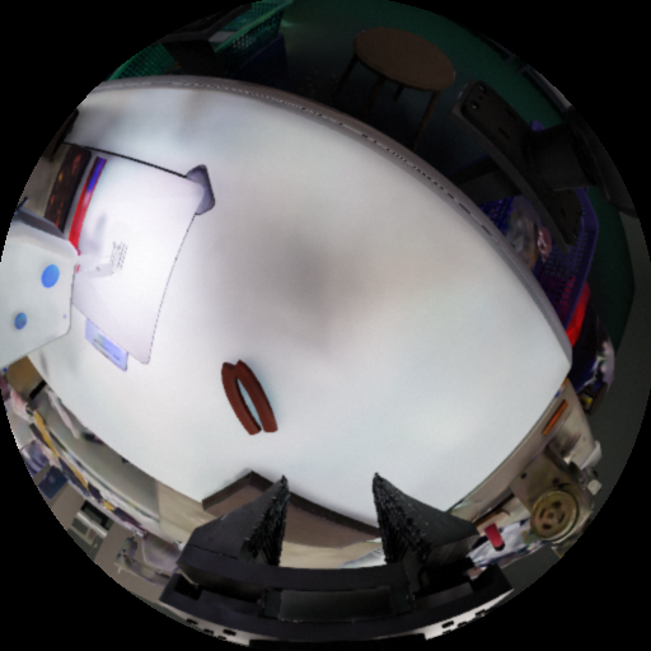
How much more depth does the surface at x=529, y=468 have than the surface at x=154, y=260? Tell me briefly.
Answer:
Roughly 131 millimetres farther from the camera.
What's the z-distance of the surface at x=246, y=365 from the camera? Answer in a sentence.
Answer:
It's 175 millimetres away.
What's the camera's distance to the surface at x=490, y=136? Answer in a sentence.
Answer:
Its depth is about 113 millimetres.
So how far away from us is the surface at x=514, y=171 in this picture? Answer in a sentence.
Answer:
Its depth is about 126 millimetres.
distance camera the surface at x=244, y=373
Tell me briefly.
Answer:
Roughly 173 millimetres.
